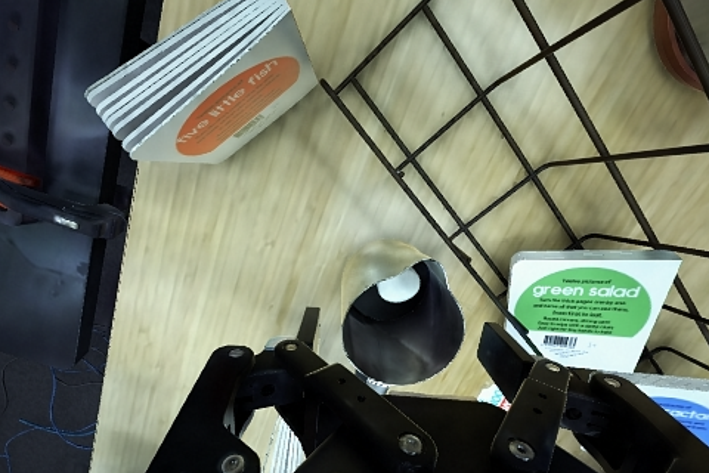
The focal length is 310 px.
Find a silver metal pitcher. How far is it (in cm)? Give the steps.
Location: (384, 358)
Edges: (365, 245), (425, 381)
Size in pixels = √((425 - 365)² + (381 - 245)²) = 149 px
True size ≈ 10.1 cm
Depth = focal length · true size / size in pixels = 310 · 10.1 / 149 = 21.0 cm
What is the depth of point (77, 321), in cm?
28.3
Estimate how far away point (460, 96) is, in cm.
20.9
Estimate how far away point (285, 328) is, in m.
0.27
